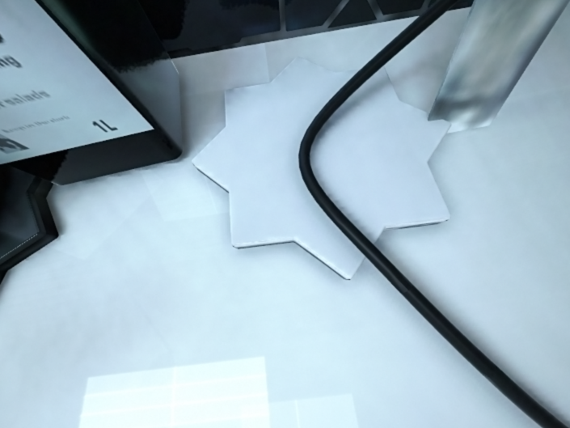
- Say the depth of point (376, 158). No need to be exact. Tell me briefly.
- The distance between the lens and point (376, 158) is 10 cm.
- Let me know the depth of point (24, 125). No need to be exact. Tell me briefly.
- By my estimate, point (24, 125) is 7 cm from the camera.
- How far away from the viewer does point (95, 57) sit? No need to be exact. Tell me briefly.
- From the lens, point (95, 57) is about 6 cm away.
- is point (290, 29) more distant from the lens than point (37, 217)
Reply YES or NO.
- YES.
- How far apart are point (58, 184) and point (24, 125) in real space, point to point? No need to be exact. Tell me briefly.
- Going straight from point (58, 184) to point (24, 125) covers 5 cm.
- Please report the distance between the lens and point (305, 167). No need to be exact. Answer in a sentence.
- From where the picture was taken, point (305, 167) is about 9 cm away.
